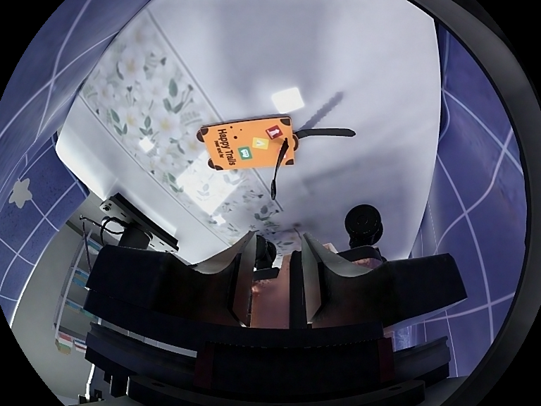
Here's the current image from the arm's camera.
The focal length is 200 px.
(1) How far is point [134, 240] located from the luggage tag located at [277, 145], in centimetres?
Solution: approx 32.0 centimetres
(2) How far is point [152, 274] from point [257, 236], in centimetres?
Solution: About 34.4 centimetres.
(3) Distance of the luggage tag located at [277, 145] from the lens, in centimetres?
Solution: Depth: 21.9 centimetres.
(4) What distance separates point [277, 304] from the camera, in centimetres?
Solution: The camera is 26.0 centimetres from point [277, 304].
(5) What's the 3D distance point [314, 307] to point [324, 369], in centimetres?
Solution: Roughly 7.3 centimetres.
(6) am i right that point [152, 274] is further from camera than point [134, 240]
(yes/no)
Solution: No
